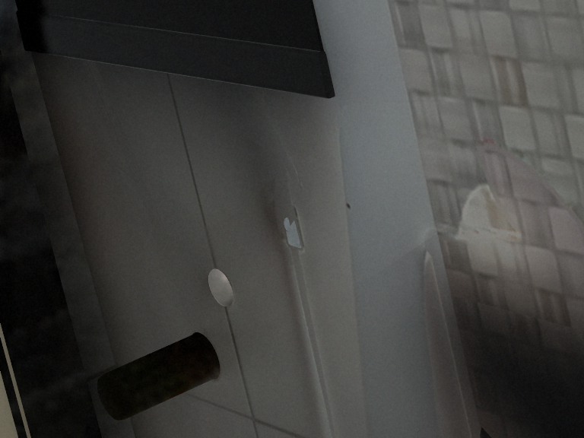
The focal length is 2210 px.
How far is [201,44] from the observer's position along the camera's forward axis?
6.047 feet

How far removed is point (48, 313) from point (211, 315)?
39.0 centimetres

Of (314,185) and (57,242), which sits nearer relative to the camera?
(314,185)

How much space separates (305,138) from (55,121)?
17.08 inches

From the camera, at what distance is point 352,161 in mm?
1729

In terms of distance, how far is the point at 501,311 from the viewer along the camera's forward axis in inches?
64.43

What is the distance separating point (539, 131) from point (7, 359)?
3.158ft

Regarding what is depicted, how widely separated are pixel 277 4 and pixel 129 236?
43.0 cm

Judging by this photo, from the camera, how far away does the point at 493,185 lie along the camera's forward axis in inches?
62.52

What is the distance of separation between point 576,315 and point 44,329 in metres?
0.92

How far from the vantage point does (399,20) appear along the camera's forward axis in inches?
63.33

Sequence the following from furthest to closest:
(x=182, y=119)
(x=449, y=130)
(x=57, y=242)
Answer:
(x=57, y=242) > (x=182, y=119) > (x=449, y=130)

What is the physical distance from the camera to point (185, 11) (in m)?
1.85

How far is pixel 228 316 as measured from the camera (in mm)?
1991

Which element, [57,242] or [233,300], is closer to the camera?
[233,300]

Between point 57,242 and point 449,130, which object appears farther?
point 57,242

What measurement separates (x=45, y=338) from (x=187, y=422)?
0.28 meters

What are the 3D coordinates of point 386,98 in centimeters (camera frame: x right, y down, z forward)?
(7.1, -9.1, 165.8)

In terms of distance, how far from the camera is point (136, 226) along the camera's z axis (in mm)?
2075

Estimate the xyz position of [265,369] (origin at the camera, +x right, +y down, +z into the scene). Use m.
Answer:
(-0.023, 0.135, 1.969)

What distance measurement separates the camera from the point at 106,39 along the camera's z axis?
1.98 metres

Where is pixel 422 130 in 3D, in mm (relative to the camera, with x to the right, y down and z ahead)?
(97, -66, 1635)

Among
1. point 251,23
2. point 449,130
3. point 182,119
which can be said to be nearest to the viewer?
point 449,130
